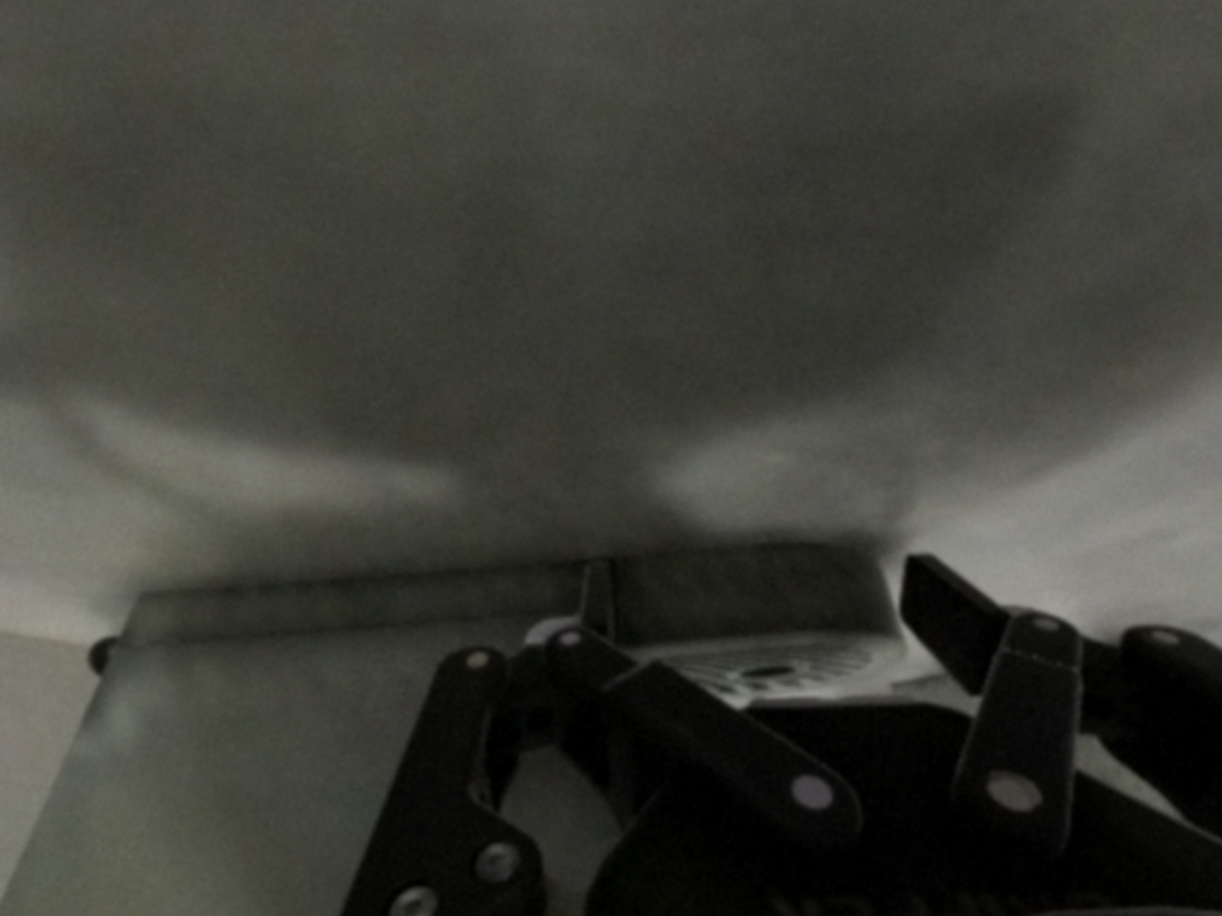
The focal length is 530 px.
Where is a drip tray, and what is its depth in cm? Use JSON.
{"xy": [767, 599], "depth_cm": 16.0}
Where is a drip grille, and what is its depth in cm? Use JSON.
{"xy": [852, 661], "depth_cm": 19.0}
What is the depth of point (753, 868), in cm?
6.5
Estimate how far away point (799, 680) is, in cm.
21.6
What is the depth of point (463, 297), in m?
0.084
